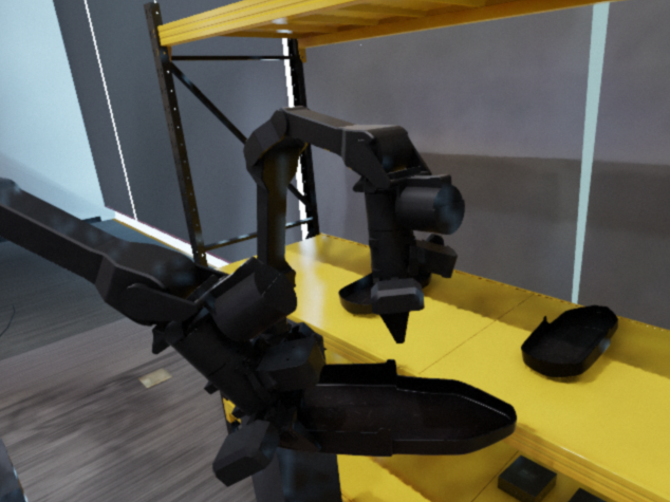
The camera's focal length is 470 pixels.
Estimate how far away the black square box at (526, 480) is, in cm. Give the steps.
True size ~ 11.7 cm
Opposite edges: (516, 498), (537, 464)
Size in the image = sqrt((537 - 516)**2 + (498 - 464)**2) = 40 px
Distance from the camera = focal length * true size / size in the image = 470 * 11.7 / 40 = 137.5 cm
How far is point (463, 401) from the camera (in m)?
0.650
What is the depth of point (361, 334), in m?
1.133
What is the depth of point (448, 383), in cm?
65.7
